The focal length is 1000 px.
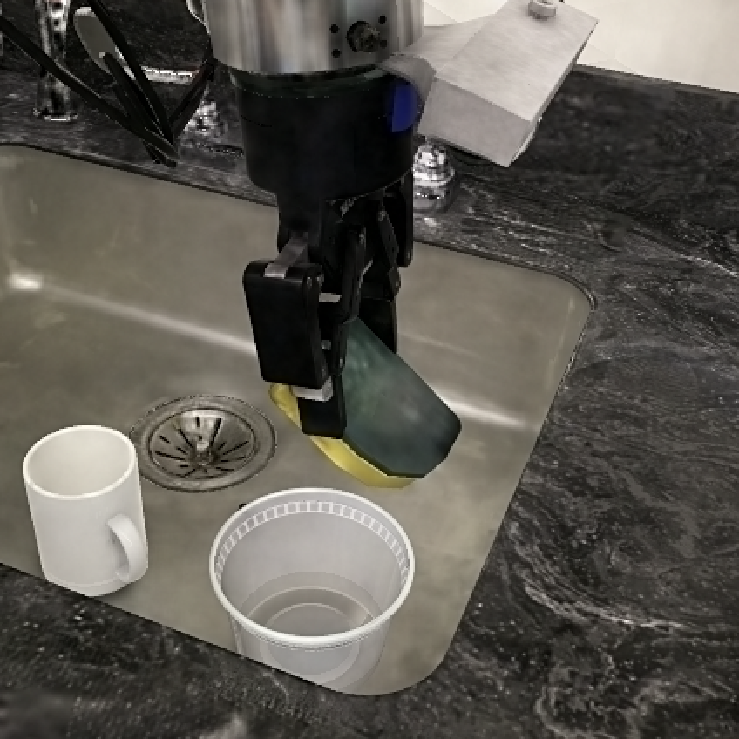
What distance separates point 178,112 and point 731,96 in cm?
45.4

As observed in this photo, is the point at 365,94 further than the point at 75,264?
No

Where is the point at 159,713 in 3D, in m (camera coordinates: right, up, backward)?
(-0.087, -0.142, -0.414)

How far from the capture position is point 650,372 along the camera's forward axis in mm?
626

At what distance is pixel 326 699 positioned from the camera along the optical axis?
423mm

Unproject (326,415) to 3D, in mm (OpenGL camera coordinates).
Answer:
(-20, -22, -472)

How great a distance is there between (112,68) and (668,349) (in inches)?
15.44

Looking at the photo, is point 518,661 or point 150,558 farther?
point 150,558

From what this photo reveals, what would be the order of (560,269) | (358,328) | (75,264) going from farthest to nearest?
(75,264) → (560,269) → (358,328)

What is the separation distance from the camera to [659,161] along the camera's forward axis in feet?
2.546

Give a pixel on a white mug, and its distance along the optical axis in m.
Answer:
(63, 483), 0.655 m

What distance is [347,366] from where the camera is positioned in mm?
501

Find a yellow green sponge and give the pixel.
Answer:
(396, 427)

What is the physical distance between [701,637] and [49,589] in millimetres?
301

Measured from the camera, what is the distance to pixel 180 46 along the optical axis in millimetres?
882

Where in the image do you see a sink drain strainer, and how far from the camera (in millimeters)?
[192, 434], 806 millimeters

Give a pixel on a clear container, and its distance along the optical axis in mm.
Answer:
[304, 542], 638 mm

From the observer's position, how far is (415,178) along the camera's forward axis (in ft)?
2.546

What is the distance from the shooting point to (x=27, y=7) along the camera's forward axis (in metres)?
0.922

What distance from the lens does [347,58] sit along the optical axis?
377 millimetres

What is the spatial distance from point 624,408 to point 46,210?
0.539m
